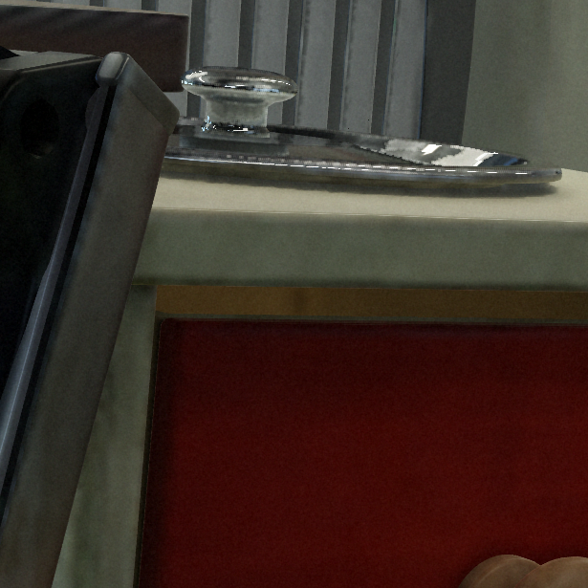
| the spot at pixel <460, 66> camera distance | 1.033 m. |
| the spot at pixel <379, 272> camera distance | 0.448 m. |
| direct distance the spot at pixel <221, 192>–the spot at pixel <342, 216> | 0.023 m. |
| the spot at pixel <562, 544> distance to camera | 0.480 m. |
